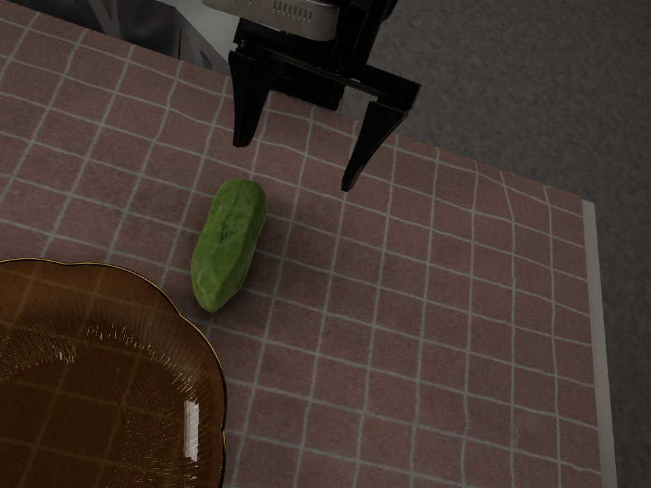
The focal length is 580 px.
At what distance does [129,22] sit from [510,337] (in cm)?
61.0

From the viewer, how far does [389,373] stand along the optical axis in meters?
0.507

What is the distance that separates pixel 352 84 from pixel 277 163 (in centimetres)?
15.4

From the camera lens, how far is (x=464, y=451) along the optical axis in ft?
1.638

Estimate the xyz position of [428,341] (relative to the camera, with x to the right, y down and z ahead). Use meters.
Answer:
(0.095, 0.089, 0.534)

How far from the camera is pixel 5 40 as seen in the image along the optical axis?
0.525 m

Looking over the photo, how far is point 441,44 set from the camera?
6.137 feet

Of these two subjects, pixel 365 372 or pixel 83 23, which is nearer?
pixel 365 372

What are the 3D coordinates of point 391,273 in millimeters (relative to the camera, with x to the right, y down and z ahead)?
(63, 28, 553)

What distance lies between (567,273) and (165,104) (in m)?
0.447

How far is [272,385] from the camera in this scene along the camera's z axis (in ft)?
1.539

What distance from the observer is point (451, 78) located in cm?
181.8

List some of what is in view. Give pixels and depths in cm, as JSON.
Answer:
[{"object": "green cucumber", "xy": [223, 239], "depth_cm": 46.4}]

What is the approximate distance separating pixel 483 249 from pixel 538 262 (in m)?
0.064

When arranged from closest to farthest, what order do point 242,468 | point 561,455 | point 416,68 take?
point 242,468
point 561,455
point 416,68

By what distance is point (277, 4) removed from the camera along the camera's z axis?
1.134 ft

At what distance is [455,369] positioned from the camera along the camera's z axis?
0.530m

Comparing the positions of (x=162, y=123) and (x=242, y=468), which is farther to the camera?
(x=162, y=123)
